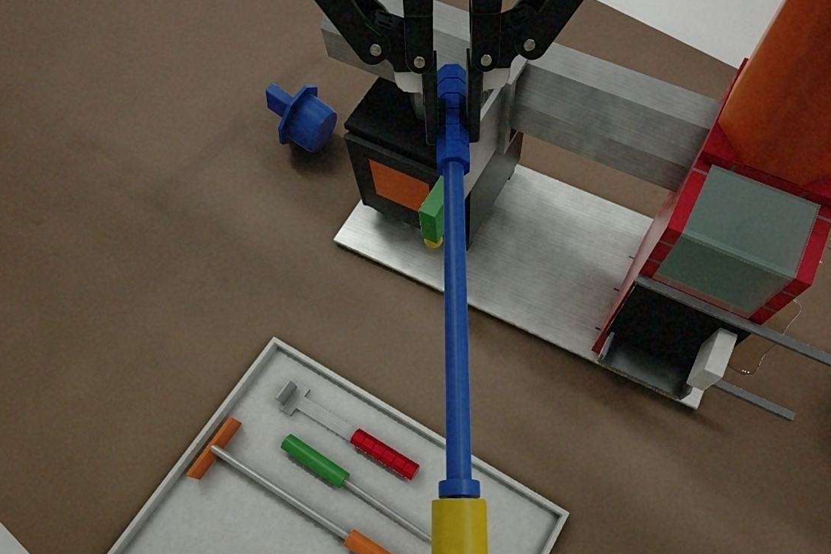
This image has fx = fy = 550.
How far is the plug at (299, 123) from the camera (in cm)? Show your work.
Real size ≈ 5.3 cm
Edges: (298, 144), (301, 87)
Size in the image = √((301 - 298)² + (144 - 87)²) = 57 px
Distance = focal length × real size / size in the image = 550 × 5.3 / 57 = 51.1 cm
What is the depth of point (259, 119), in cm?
59.0
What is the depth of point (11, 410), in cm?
48.0
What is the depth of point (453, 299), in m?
0.233
